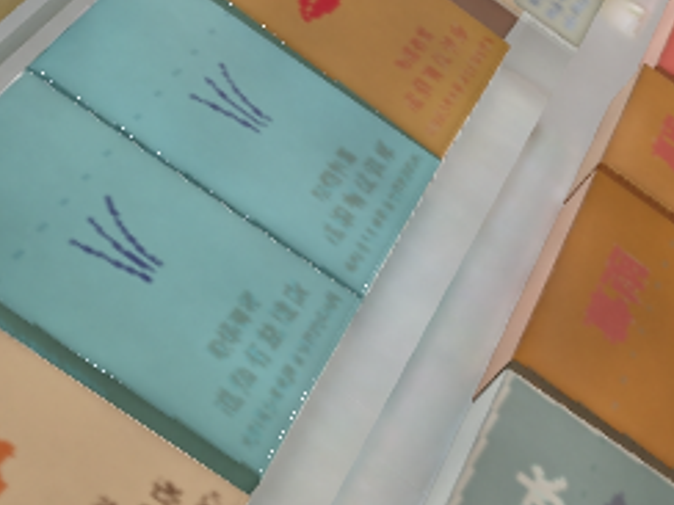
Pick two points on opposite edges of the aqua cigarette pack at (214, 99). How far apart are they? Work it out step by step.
Actual size ≈ 8.1 cm
Endpoints: (85, 11), (403, 230)
Size in the image = √((403 - 85)² + (230 - 11)²) = 386 px
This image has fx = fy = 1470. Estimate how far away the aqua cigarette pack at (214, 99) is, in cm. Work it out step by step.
Distance = focal length × actual size / size in the image = 1470 × 8.1 / 386 = 30.8 cm
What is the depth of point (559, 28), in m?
0.378
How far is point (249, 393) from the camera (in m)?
0.268
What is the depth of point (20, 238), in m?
0.263
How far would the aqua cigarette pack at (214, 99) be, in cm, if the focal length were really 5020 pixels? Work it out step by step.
Distance = focal length × actual size / size in the image = 5020 × 8.1 / 386 = 105.3 cm
